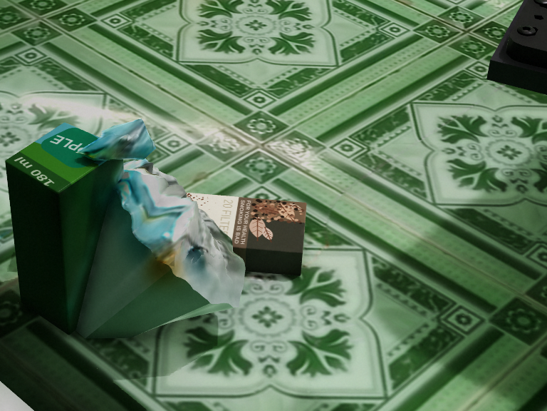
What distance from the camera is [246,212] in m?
0.856

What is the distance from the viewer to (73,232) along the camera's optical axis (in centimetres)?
73.0

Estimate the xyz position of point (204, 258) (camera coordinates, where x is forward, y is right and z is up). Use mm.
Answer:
(744, -45, -35)

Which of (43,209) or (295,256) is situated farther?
(295,256)

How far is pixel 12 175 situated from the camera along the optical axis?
72.6 cm

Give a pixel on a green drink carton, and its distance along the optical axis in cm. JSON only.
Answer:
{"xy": [38, 177], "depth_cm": 71.1}

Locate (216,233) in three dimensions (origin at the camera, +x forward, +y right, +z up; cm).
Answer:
(79.3, -3.9, -2.0)

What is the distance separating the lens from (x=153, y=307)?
74.5 cm

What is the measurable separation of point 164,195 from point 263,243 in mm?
104

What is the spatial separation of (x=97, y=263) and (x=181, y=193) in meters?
0.074

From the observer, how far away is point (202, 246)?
748 millimetres

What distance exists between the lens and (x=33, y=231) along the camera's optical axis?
0.741m

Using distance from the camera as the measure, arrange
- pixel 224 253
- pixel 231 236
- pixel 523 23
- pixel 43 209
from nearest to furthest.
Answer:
pixel 523 23 < pixel 43 209 < pixel 224 253 < pixel 231 236

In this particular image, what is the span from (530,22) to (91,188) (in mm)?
293

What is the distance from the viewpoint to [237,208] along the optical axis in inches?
33.83

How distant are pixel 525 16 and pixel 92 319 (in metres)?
0.347

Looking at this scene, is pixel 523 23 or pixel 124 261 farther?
pixel 124 261

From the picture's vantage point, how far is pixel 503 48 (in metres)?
0.610
